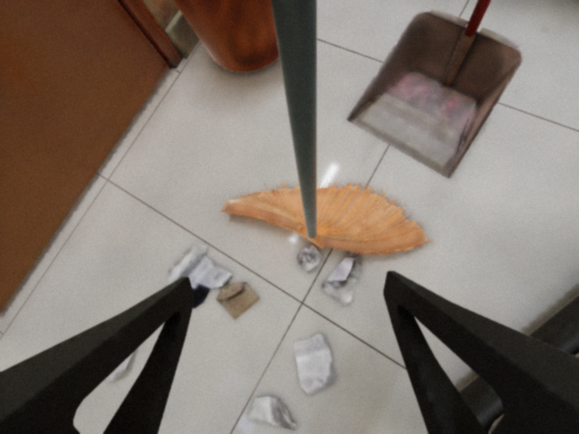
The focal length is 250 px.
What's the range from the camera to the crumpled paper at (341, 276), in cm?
I'd say 50.8 centimeters.
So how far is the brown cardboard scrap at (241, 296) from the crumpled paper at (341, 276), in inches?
Around 8.8 inches, point to point.
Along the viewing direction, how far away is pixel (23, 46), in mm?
437 millimeters.
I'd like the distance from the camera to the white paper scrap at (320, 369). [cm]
Approximately 49.5 centimeters.
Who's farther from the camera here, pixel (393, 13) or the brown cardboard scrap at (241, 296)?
Pixel (393, 13) is the farther one.
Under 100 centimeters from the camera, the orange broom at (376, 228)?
yes
